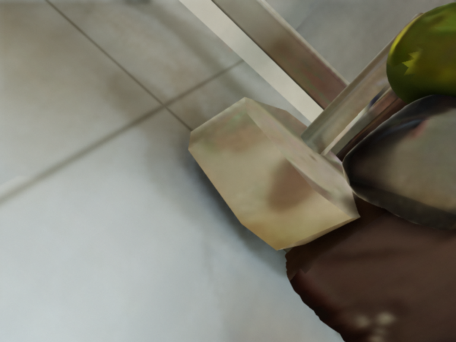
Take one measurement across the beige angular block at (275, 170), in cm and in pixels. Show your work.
Physical size: about 13.5 cm
Edges: (229, 106), (322, 235)
Size in the image = sqrt((322 - 229)^2 + (235 - 106)^2) = 159 px
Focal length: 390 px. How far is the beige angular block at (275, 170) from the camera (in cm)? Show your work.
Distance from the camera = focal length * physical size / size in the image = 390 * 13.5 / 159 = 33.1 cm
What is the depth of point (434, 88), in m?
0.273
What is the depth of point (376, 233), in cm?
28.9
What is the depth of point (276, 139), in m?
0.315
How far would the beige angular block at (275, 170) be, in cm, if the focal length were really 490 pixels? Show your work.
Distance from the camera = focal length * physical size / size in the image = 490 * 13.5 / 159 = 41.6 cm
